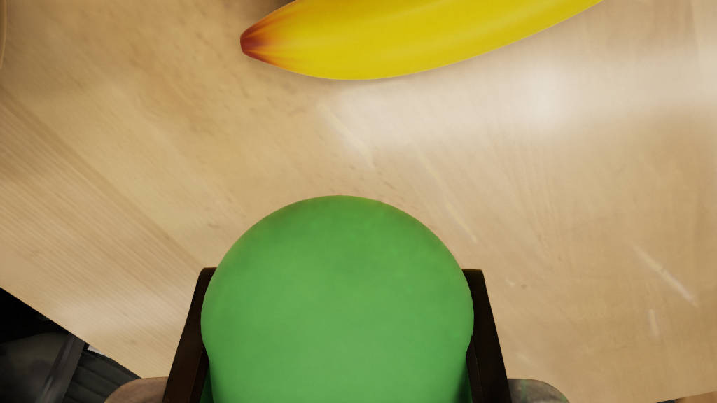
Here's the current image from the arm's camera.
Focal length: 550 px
(1) Let me know the depth of the spot at column 30, row 229. Answer in a sentence.
Solution: The spot at column 30, row 229 is at a depth of 29.2 cm.
(2) Work out how far the spot at column 349, row 184 is from the camera's viewpoint. Answer in a sentence.
Solution: The camera is separated from the spot at column 349, row 184 by 26.4 cm.
(3) How far from the camera would you say the spot at column 650, row 189 is? Answer in a sentence.
Solution: The spot at column 650, row 189 is at a depth of 26.0 cm.
(4) Assess if the spot at column 458, row 73 is at a larger distance from the camera than the spot at column 276, row 320. (Y/N)
Solution: Y.
(5) How far are the spot at column 40, row 386 and the spot at column 81, row 341 from each other? Answer in a sentence.
Solution: Between the spot at column 40, row 386 and the spot at column 81, row 341, the distance is 22.7 cm.
(6) What distance is the spot at column 81, row 341 from the camera at? Answer in a sentence.
Solution: The estimated depth of the spot at column 81, row 341 from the camera is 114.3 cm.
(7) Report the depth value at the spot at column 40, row 386. Answer in a sentence.
Solution: The camera sees the spot at column 40, row 386 at a depth of 125.4 cm.
